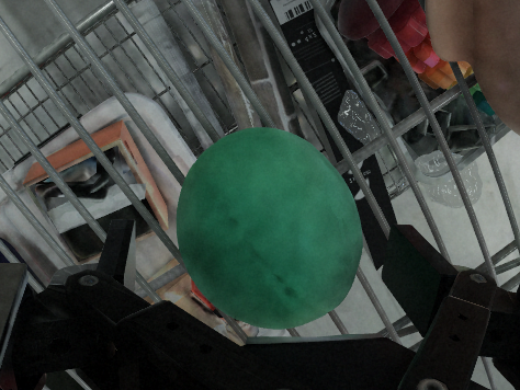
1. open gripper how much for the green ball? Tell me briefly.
Something like 2.4 inches.
